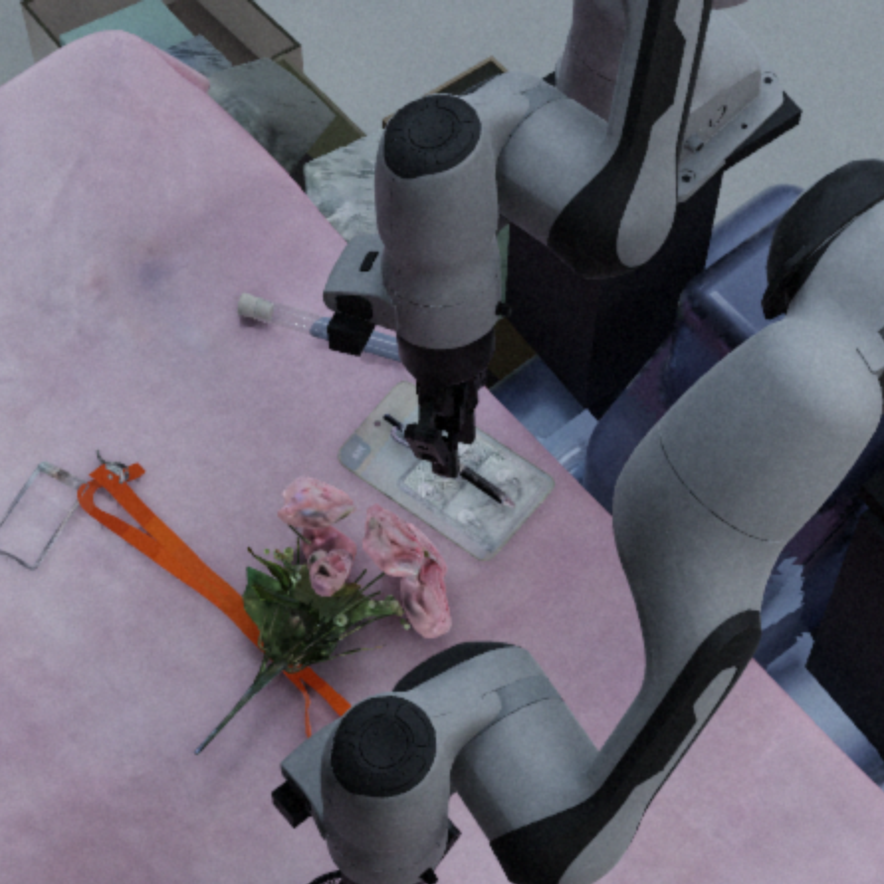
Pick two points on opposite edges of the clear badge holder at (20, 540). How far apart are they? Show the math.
True span ≈ 9.6 cm
Edges: (8, 558), (66, 471)
Span in pixels = √((66 - 8)² + (558 - 471)²) = 105 px
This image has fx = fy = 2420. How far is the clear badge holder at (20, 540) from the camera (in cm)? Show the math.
Depth = focal length · true span / span in pixels = 2420 · 9.6 / 105 = 221.3 cm
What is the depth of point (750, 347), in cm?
144.3
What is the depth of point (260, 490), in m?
2.114
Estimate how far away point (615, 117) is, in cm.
166.5
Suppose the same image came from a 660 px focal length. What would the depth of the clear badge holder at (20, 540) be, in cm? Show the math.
Depth = focal length · true span / span in pixels = 660 · 9.6 / 105 = 60.3 cm
